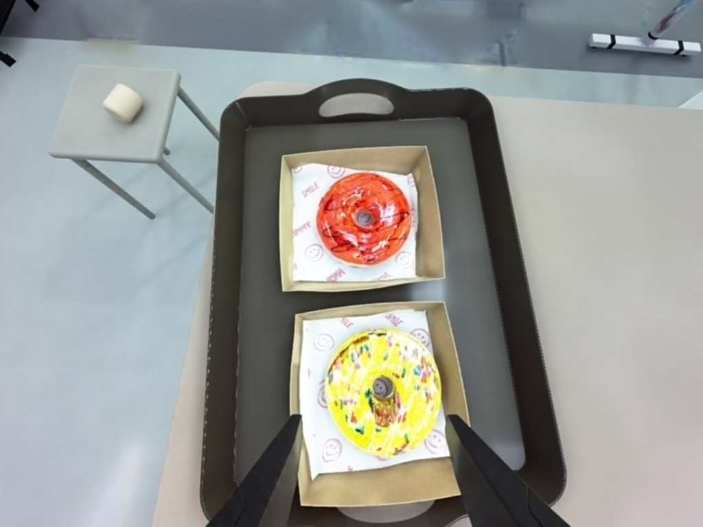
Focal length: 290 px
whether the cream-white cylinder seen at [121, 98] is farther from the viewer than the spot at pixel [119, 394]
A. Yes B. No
B
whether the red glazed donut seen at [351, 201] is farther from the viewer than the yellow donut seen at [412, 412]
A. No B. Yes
B
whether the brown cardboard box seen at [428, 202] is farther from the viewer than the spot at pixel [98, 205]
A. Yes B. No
B
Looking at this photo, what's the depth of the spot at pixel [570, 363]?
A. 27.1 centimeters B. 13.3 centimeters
A
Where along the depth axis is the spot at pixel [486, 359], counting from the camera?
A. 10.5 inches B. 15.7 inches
A
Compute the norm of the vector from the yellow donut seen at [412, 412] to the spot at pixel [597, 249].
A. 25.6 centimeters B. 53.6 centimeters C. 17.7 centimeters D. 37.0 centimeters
A
